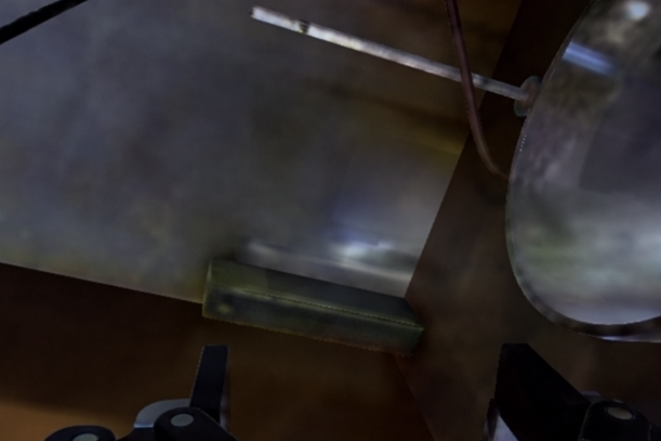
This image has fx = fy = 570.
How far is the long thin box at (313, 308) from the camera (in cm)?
32.4
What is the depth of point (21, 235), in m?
0.329
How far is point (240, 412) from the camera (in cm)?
27.0
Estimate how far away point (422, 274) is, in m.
0.347
